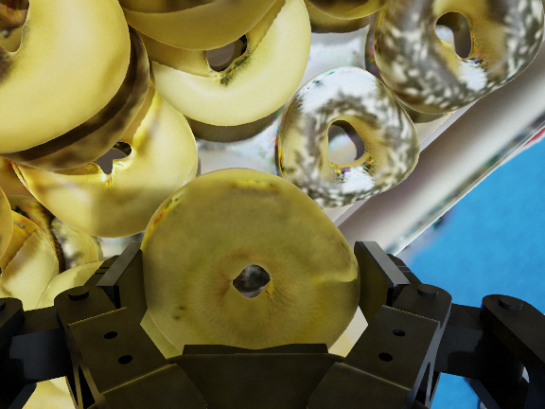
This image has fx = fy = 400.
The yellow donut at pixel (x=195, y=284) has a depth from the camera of 13 centimeters.
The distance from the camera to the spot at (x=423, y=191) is 19 centimeters.
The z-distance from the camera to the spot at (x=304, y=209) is 13 centimeters.
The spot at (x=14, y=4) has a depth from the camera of 12 centimeters.
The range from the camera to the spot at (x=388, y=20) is 18 centimeters.
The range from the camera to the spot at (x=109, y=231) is 17 centimeters.
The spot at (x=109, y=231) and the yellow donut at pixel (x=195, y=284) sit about 6 centimeters from each other.
